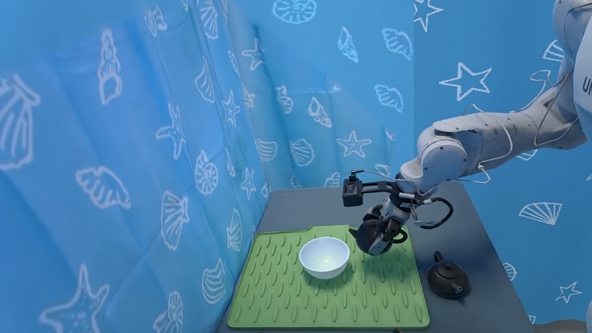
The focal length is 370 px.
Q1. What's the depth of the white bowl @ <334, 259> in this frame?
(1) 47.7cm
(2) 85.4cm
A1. 2

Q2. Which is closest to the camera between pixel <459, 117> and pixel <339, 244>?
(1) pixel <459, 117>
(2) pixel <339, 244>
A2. 1

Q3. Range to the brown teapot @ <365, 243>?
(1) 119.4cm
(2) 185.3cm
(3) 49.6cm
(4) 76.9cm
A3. 4

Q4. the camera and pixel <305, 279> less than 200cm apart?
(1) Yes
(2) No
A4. 1

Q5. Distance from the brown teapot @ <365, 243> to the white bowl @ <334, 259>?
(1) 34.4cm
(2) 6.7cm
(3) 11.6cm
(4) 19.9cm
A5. 3

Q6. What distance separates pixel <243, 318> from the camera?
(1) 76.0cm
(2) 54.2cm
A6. 1

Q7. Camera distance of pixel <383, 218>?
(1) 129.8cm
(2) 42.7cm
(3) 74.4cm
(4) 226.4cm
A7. 3

